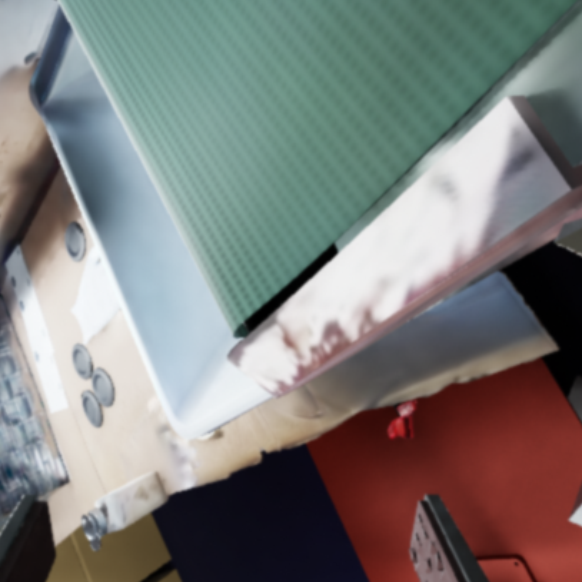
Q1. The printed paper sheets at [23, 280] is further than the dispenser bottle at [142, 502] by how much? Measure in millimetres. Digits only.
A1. 230

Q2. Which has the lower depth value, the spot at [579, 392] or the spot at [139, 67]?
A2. spot at [139, 67]

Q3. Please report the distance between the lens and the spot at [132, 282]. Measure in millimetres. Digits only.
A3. 493

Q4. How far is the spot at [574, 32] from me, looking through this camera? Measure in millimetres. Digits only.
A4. 132

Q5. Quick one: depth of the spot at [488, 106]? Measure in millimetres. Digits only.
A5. 152

